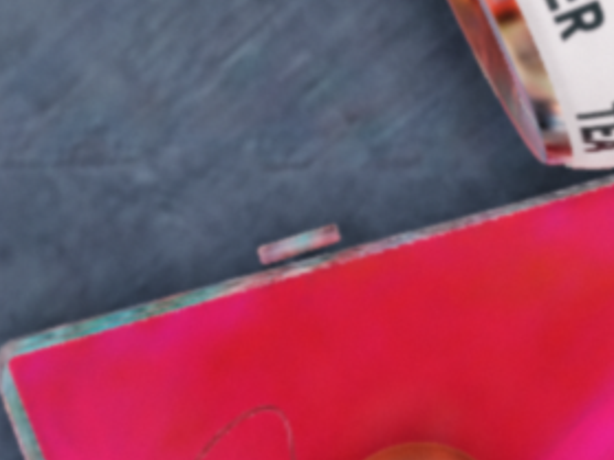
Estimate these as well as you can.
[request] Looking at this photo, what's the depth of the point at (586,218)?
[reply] 18.2cm
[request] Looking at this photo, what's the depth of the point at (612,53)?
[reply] 12.5cm
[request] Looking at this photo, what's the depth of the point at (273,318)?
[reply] 18.8cm
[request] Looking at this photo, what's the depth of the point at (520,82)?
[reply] 13.4cm
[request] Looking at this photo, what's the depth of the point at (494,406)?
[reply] 18.9cm
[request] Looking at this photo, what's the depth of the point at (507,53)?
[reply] 13.3cm
